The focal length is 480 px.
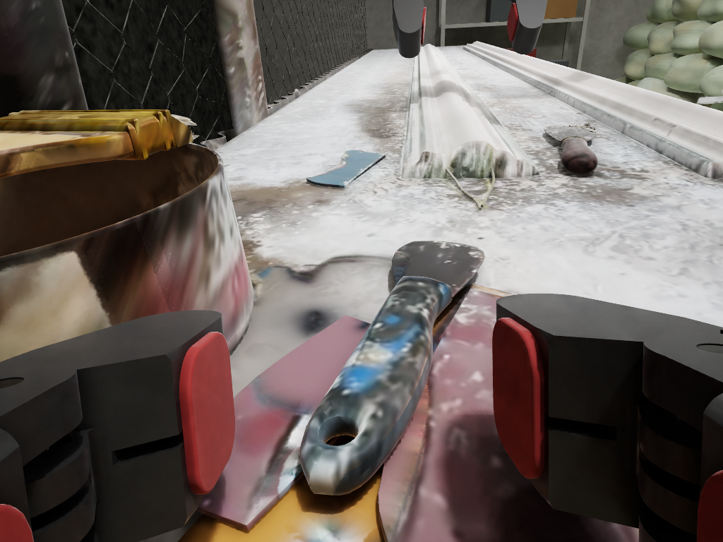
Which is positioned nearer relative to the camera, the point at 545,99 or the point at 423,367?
the point at 423,367

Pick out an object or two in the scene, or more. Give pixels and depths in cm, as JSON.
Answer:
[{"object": "wide paint brush", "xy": [27, 140], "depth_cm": 21.6}, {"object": "scraper", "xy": [584, 159], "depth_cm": 41.5}, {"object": "white molding", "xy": [434, 128], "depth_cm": 54.0}, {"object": "putty knife", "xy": [401, 362], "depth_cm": 16.9}, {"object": "flat blue shard", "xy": [351, 168], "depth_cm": 47.4}]

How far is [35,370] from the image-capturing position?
85mm

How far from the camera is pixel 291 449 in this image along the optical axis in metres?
0.16

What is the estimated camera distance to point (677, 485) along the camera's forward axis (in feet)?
0.26

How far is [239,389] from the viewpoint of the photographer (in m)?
0.19

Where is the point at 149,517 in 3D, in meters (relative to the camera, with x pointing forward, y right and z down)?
(0.098, -0.043, 0.051)

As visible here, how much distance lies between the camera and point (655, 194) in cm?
37.3

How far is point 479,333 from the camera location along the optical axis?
0.21m

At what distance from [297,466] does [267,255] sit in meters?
0.18

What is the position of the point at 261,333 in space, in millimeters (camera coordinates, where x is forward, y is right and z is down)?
(228, -48, 30)

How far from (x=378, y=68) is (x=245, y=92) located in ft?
3.06

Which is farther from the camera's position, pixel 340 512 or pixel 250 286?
pixel 250 286

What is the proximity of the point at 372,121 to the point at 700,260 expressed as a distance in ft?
1.74

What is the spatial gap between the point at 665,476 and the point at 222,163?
0.649ft

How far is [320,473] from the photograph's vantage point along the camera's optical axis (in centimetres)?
13.2

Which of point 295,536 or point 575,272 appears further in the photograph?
point 575,272

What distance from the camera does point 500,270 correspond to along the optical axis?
0.27 meters
